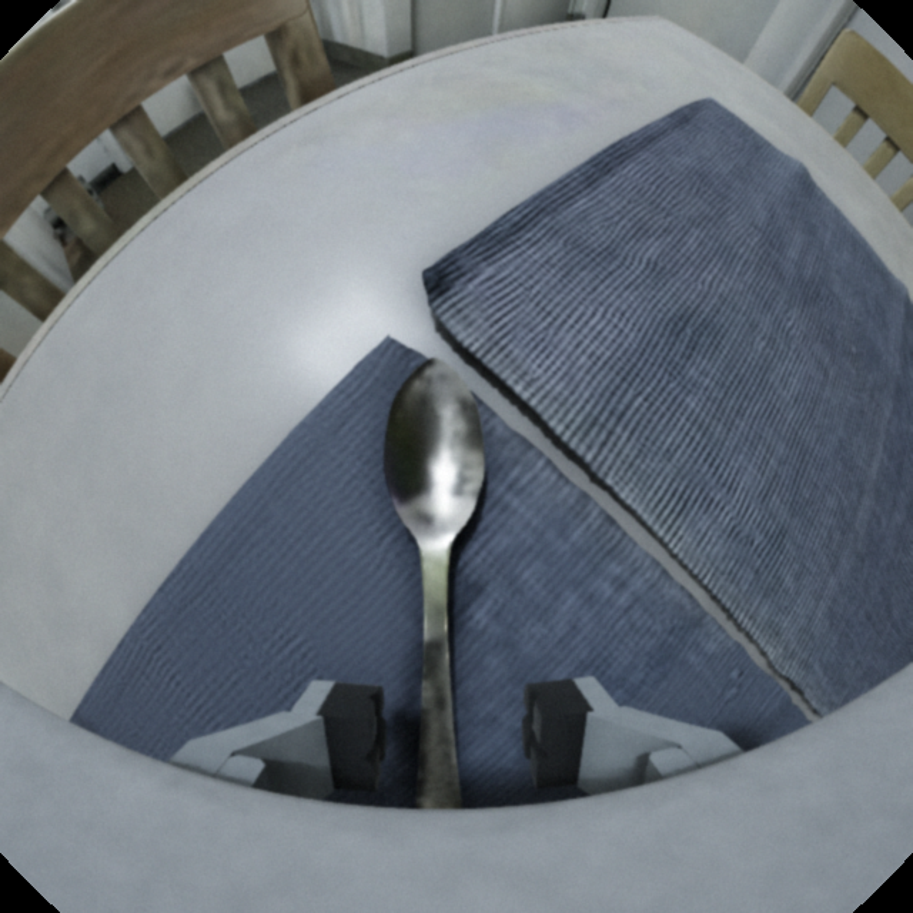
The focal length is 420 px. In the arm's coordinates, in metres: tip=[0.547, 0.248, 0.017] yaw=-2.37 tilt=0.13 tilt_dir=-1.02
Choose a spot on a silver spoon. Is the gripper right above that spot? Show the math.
Silver spoon: at (420, 445)
Going straight down, the gripper lands at: (448, 668)
Gap right in the image ≈ -0.009 m
Gap up in the image ≈ 0.067 m
Image right, in the arm's axes = (cos(yaw), sin(yaw)) = (cos(-2.37), sin(-2.37)) = (-0.717, -0.697)
Image up, in the arm's axes = (-sin(yaw), cos(yaw)) = (0.697, -0.717)
Move = gap right × image right + gap up × image up = -0.009 × (-0.717, -0.697) + 0.067 × (0.697, -0.717) = (0.053, -0.042) m
Target = tip + move = (0.547, 0.248) + (0.053, -0.042) = (0.600, 0.206) m
Length of the move = √(0.053² + (-0.042)²) = 0.068 m
Lined up (within 0.02 m)? 0.068 ≥ 0.02, so no
